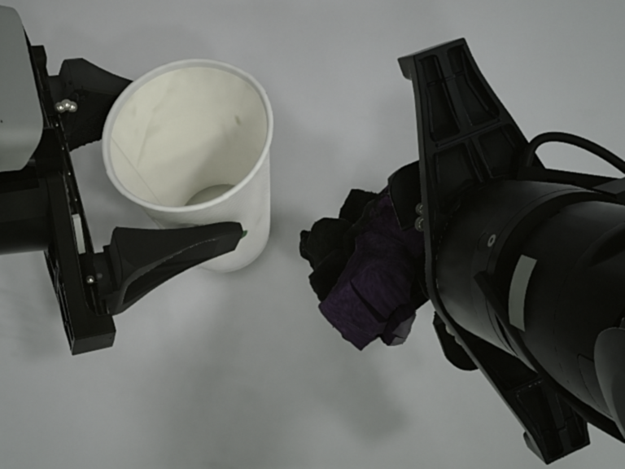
Could you estimate how far the white paper cup seen at (163, 122) is from the camera?
45.5 cm
What is the depth separation between point (125, 121) and point (225, 279), the farther of the two?
7.7 cm
What is the depth value of point (597, 104)?
53.8 cm
Which one's nearer, point (243, 361) or point (497, 22)?
Point (243, 361)
How far is the white paper cup seen at (163, 122) to point (383, 166)?
14.4 cm
Estimate the distance from the camera to point (383, 166).
52.9 cm
Guess how far point (274, 230) is from the lens.
51.6 cm
